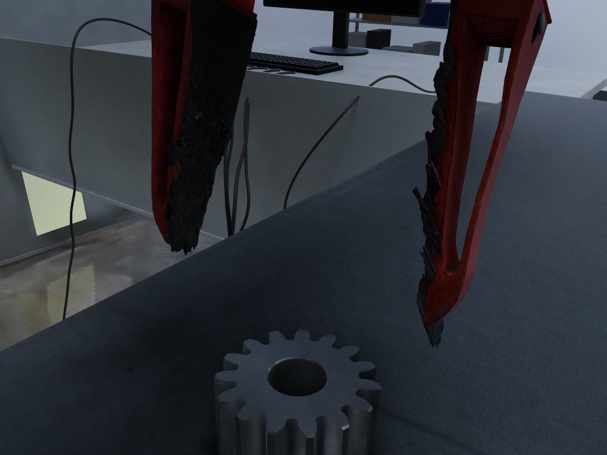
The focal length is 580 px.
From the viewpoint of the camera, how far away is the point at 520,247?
28.1cm

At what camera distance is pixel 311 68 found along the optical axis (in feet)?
5.058

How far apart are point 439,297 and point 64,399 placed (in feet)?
0.402

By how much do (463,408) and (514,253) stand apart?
0.119 meters

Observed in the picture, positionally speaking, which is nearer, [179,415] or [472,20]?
[472,20]

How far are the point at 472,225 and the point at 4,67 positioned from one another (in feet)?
5.987

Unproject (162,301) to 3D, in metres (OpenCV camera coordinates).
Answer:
(-0.055, 0.029, 0.228)

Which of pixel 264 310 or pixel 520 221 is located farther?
pixel 520 221

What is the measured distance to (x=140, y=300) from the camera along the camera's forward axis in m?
0.229

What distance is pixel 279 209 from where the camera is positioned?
1.267m

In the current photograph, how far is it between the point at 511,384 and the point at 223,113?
125 millimetres

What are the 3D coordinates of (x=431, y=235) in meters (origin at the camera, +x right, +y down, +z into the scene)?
(0.025, 0.002, 0.112)

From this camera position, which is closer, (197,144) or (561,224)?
(197,144)

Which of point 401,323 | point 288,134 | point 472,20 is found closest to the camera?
point 472,20

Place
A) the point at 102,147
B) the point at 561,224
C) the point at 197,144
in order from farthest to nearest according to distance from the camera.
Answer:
1. the point at 102,147
2. the point at 561,224
3. the point at 197,144

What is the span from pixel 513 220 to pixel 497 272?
2.62 inches

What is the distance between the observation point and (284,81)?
44.32 inches

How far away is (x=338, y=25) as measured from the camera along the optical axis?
6.327ft

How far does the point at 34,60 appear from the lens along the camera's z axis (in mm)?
1547

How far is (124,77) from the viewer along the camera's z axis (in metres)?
1.382

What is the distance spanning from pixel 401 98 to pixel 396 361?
86.3 centimetres

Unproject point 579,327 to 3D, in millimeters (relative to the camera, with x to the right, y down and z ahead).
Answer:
(104, 38, 219)

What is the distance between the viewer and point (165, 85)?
0.146m
